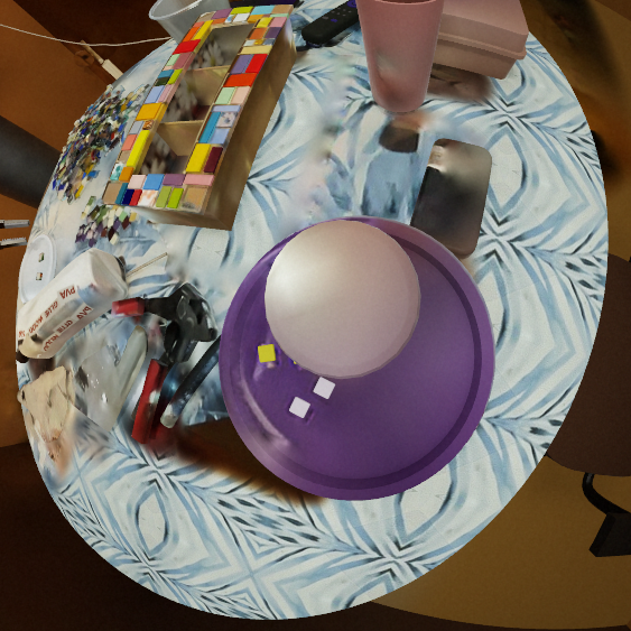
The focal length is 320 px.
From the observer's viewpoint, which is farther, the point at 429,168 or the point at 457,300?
the point at 429,168

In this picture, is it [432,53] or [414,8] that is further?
[432,53]

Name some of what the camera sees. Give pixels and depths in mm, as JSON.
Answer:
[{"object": "pink tumbler", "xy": [407, 61], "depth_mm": 215}, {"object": "dark case", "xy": [458, 201], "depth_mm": 261}, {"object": "white glue bottle", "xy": [81, 300], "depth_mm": 283}, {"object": "red handled tile nippers", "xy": [196, 321], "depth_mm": 299}, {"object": "clear plastic packaging", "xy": [113, 383], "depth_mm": 315}, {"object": "short cylinder", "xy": [336, 290], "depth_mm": 161}]

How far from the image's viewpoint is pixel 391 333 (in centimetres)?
15.4

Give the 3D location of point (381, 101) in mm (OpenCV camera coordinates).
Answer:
(69, -231, 289)

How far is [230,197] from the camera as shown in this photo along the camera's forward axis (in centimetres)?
29.6

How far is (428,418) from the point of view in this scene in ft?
0.663

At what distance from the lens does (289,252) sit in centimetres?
16.8

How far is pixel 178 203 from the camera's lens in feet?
0.785

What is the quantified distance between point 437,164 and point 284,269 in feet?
0.669

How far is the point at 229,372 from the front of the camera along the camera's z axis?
224mm

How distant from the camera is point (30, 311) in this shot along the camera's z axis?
0.963ft

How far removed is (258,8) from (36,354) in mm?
508

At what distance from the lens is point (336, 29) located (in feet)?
1.037

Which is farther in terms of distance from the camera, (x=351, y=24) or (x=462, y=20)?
(x=351, y=24)

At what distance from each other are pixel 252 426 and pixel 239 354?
0.053 meters

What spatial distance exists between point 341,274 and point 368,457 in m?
0.130

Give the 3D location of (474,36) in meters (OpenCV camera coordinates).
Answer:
(0.172, -0.312, 0.231)
